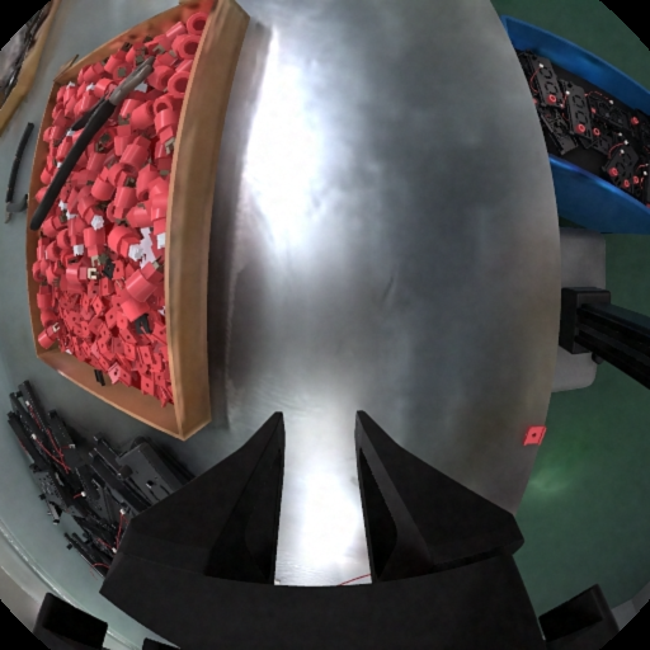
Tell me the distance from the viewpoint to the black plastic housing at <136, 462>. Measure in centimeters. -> 20.2 cm
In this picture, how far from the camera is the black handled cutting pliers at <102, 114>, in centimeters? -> 11.9 cm
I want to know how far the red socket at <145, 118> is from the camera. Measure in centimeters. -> 12.8 cm
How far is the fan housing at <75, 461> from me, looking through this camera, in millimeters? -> 225 mm
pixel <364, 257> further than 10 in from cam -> No
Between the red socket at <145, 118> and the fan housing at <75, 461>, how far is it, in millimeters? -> 350 mm
